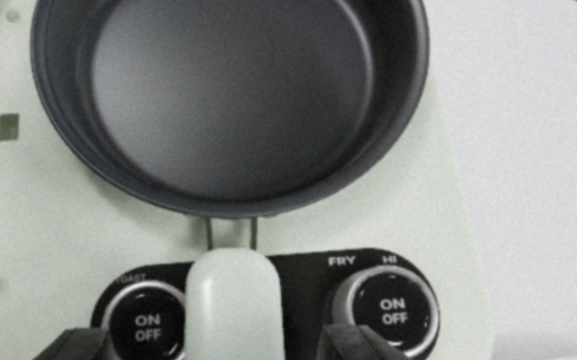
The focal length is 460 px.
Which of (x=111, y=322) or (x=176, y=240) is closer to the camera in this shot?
(x=111, y=322)

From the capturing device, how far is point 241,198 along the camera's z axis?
199 mm

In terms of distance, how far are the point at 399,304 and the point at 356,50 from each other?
0.413ft

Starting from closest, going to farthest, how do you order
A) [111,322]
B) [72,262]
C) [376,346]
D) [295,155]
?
1. [376,346]
2. [111,322]
3. [72,262]
4. [295,155]

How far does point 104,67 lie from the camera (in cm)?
21.1

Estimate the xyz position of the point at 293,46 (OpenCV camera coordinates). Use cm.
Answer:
(0.1, -6.4, 22.8)

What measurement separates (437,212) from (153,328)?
0.401ft

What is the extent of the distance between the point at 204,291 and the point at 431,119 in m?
0.128

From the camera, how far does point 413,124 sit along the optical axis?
8.30 inches

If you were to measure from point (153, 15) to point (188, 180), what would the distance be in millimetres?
88

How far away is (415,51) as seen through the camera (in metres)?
0.201

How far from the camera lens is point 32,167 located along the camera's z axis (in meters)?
0.179

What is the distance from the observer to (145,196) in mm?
162

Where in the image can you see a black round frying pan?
(277, 86)

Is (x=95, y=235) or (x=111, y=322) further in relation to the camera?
(x=95, y=235)

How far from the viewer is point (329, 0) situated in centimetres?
24.0

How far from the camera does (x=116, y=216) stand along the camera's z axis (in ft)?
0.584

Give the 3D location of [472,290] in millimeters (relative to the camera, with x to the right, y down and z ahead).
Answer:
(70, 43, 190)
